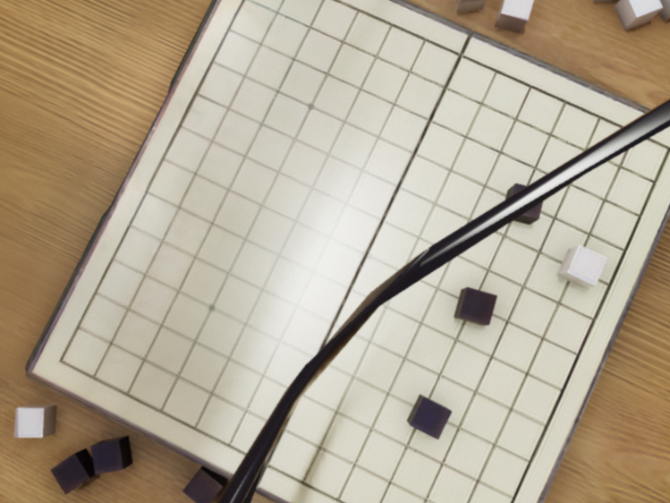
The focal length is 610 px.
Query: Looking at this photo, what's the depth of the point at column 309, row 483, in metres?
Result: 0.214
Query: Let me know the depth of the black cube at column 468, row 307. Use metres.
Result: 0.211
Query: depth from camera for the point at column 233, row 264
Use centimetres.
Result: 22.4
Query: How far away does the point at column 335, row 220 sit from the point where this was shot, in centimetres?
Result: 22.6
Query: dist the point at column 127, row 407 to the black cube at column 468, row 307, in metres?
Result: 0.127
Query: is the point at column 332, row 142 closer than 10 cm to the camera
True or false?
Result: false
